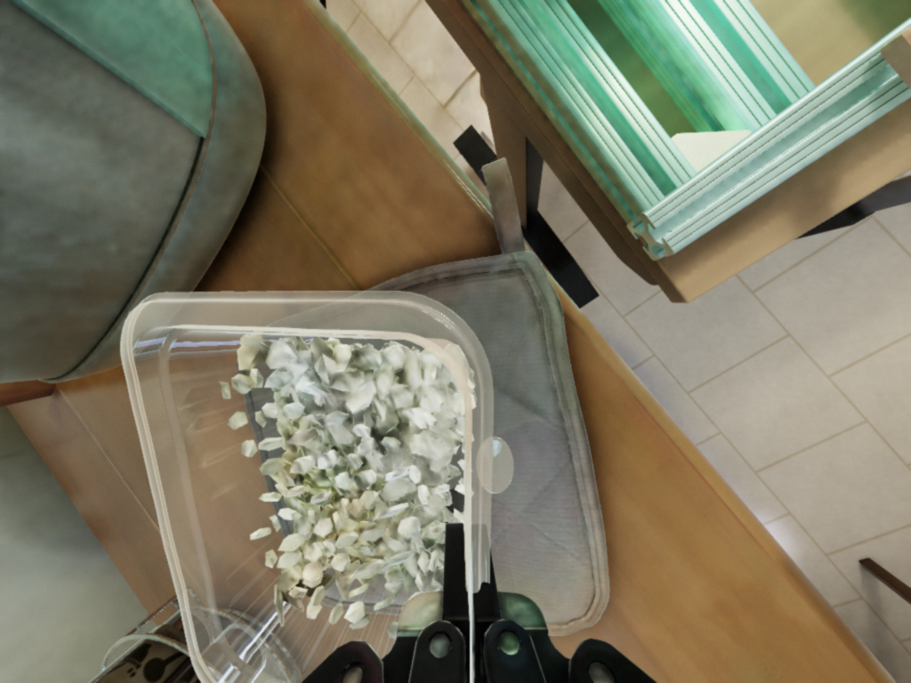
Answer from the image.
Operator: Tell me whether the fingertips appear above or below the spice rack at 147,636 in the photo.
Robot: above
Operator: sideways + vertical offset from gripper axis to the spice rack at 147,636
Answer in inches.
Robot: left: 8.7, down: 5.1
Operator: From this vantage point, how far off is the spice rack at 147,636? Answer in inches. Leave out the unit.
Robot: 7.6
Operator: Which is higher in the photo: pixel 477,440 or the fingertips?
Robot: pixel 477,440
